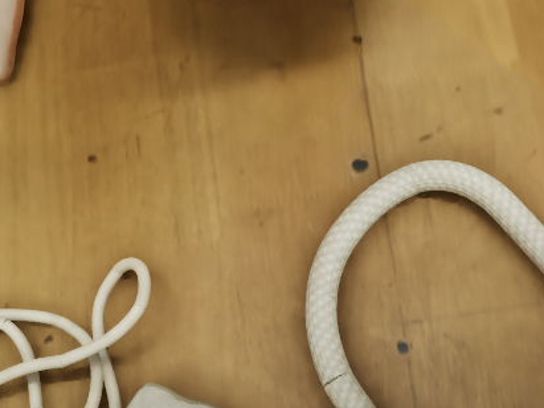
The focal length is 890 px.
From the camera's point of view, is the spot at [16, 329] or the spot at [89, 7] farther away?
spot at [89, 7]
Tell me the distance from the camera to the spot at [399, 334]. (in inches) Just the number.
15.1
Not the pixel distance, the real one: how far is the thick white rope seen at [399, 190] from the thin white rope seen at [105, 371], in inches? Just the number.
6.0
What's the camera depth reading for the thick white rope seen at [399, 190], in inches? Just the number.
15.6
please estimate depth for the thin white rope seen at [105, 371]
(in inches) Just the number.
15.3
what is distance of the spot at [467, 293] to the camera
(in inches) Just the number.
15.2
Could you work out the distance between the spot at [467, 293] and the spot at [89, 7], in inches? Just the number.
9.9
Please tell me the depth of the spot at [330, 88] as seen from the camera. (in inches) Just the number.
17.2
